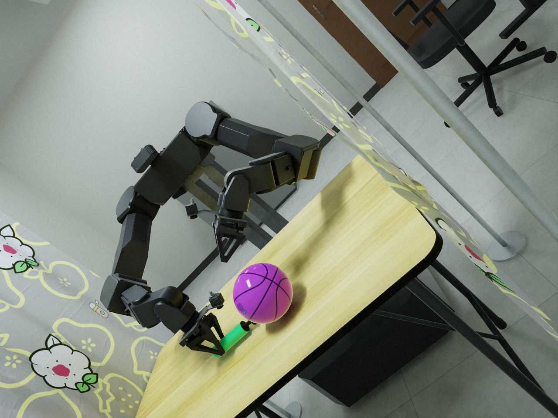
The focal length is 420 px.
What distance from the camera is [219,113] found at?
1.33 m

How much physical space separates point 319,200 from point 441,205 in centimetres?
109.5

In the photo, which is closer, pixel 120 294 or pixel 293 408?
pixel 120 294

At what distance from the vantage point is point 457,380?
4.480ft

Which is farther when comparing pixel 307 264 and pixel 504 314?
pixel 504 314

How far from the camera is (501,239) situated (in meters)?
1.55

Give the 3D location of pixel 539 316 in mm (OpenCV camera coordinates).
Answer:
(462, 190, 743)

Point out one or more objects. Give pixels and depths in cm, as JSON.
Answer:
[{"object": "purple mini basketball", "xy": [264, 293], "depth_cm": 85.9}, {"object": "booth curtain", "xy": [383, 165], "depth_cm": 82.6}, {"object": "green hand pump", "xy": [234, 337], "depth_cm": 99.2}]

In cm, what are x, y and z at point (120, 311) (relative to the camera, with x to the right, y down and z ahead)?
(-41.7, 27.1, 110.5)

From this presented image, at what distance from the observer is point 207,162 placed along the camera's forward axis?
4.840 feet

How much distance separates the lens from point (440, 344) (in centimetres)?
151.8

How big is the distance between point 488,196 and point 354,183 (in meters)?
1.04

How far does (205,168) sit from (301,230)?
20.13 inches

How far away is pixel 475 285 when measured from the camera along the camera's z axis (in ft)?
5.16

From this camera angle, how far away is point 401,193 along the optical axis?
703mm

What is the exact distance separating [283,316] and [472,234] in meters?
1.18

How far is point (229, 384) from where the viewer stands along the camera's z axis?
91.0 cm

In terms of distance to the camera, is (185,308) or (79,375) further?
(79,375)
